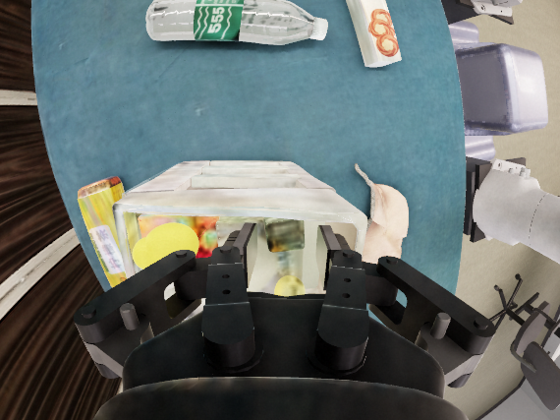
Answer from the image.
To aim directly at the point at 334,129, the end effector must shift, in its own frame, up.
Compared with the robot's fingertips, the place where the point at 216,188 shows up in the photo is higher.
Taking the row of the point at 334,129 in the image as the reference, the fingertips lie below it.
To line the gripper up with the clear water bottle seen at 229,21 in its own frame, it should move 0.066 m left and 0.199 m up.
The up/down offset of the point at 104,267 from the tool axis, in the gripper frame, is 0.091 m down.
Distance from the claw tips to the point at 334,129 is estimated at 0.263 m.
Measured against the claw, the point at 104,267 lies left.
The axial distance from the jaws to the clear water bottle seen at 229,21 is 0.157 m.
